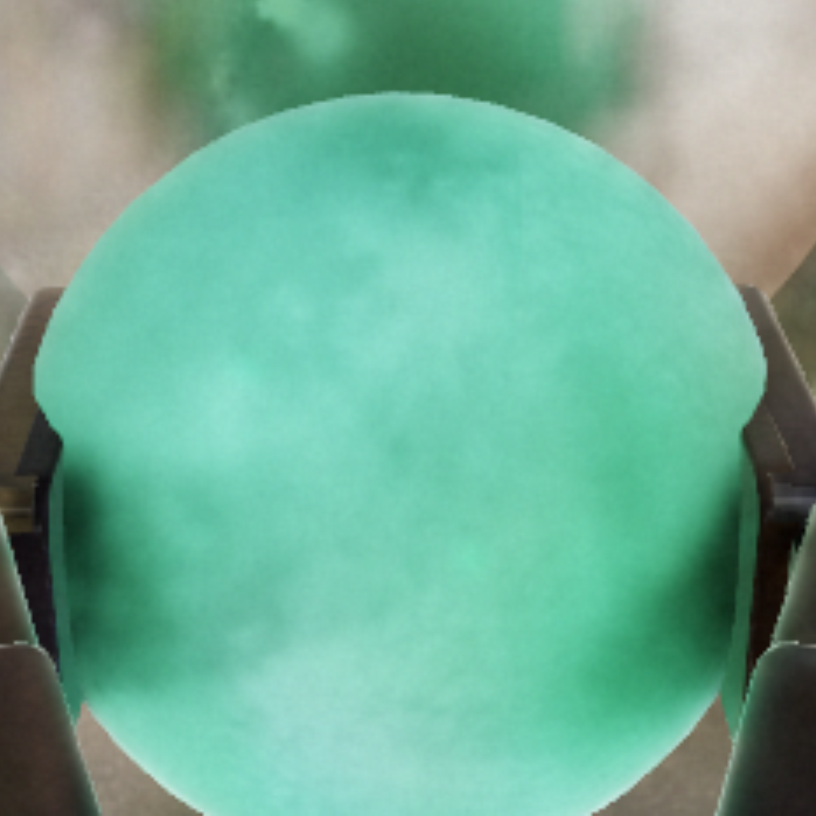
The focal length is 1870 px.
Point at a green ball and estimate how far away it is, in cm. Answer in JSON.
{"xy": [530, 597], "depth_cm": 12.1}
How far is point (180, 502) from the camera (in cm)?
12.3
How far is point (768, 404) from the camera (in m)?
0.135
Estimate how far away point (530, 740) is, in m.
0.125
